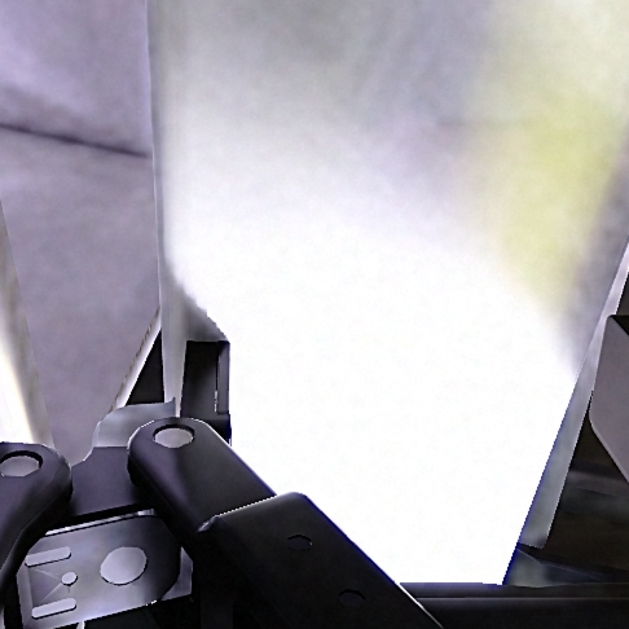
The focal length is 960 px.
Prompt: What's the camera depth reading for pixel column 360, row 154, in centimetres? A rough figure will do.
Response: 13 cm.

Prompt: What's the camera depth reading for pixel column 70, row 130, in centimetres? A rough figure will do.
Response: 60 cm.

Prompt: What's the camera depth reading for pixel column 119, row 452, in centimetres? A rough figure will do.
Response: 12 cm.

Prompt: What's the camera depth reading for pixel column 351, row 71, in centimetres? A rough figure will do.
Response: 12 cm.

